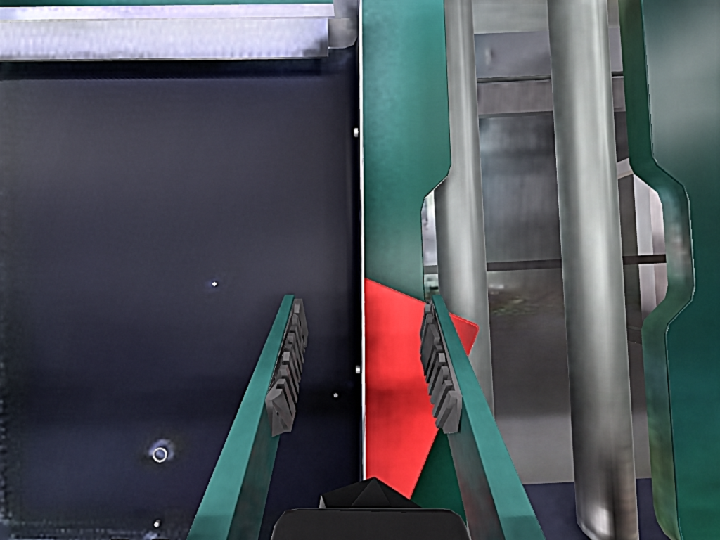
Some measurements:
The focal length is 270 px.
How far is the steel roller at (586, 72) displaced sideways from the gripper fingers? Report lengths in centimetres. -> 18.2 centimetres to the right, approximately.
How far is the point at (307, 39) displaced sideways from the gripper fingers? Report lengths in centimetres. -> 3.2 centimetres to the left, approximately.
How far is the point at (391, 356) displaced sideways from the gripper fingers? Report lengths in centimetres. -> 2.0 centimetres to the right, approximately.
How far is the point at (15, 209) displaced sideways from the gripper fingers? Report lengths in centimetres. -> 22.9 centimetres to the left, approximately.
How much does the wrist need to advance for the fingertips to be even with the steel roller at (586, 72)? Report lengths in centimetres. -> 18.8 centimetres or so.
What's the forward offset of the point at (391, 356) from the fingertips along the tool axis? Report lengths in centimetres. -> Roughly 2.2 centimetres ahead of the tips.
